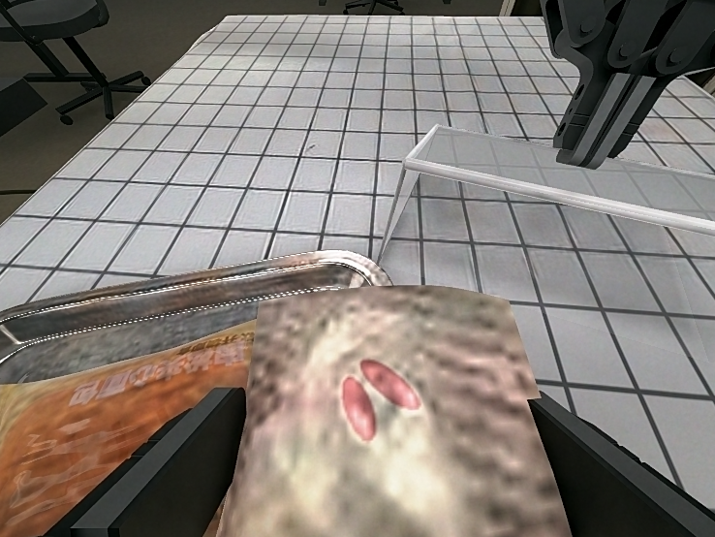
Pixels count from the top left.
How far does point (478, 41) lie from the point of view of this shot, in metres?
0.39 metres

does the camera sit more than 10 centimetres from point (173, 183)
Yes

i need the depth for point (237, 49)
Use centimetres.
40 centimetres

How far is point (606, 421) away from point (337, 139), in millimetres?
296 millimetres

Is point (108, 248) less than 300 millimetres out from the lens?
Yes

